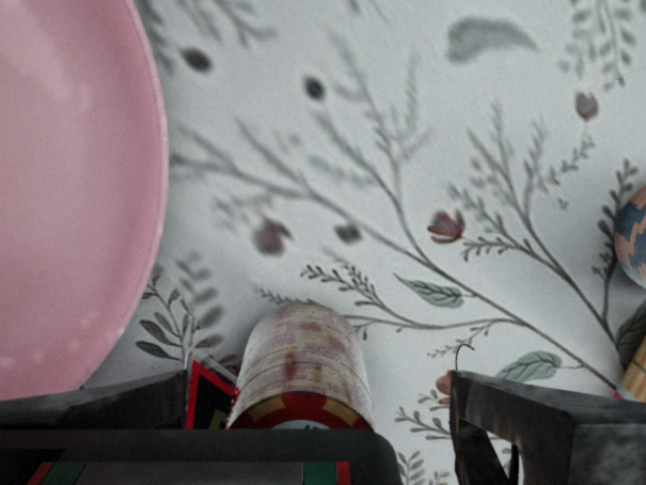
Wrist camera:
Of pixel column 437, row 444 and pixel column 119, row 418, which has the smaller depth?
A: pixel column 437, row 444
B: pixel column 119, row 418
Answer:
B
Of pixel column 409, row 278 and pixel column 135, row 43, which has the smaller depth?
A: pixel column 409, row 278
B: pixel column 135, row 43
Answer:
B
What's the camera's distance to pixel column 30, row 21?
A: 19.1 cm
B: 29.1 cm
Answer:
A
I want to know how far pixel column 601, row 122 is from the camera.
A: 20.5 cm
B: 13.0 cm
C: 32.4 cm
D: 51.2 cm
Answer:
A
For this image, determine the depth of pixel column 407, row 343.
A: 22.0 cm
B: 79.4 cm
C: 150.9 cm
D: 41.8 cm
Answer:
A
